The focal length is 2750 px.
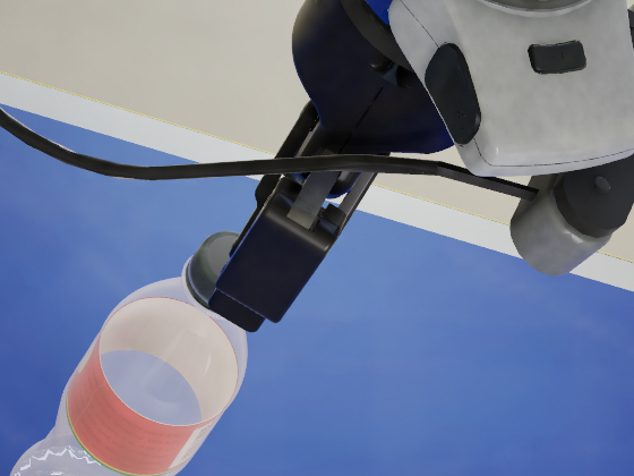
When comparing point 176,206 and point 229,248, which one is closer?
point 229,248

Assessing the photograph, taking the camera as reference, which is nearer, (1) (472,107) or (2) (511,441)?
(1) (472,107)

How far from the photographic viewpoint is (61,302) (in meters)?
1.343

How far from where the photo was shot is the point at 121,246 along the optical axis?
4.512 feet

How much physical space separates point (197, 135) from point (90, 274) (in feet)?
0.375

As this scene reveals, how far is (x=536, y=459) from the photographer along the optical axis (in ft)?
4.604

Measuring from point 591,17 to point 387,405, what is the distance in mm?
513

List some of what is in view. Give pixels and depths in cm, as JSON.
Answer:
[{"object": "clear plastic bottle", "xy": [133, 383], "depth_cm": 112.0}]

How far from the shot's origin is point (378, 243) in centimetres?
144.0

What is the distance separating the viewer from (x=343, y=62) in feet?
3.077

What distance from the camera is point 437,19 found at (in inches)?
34.75

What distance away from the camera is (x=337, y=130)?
95.8 centimetres

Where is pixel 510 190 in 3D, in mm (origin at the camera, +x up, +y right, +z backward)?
(16, 65, -929)

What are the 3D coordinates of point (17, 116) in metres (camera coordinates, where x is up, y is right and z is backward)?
(0.062, -0.152, -1.394)

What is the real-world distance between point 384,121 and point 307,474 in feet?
1.403

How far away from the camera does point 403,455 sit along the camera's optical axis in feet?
4.504

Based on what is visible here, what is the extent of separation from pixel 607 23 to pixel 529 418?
0.539 metres

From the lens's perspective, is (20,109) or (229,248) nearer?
(229,248)
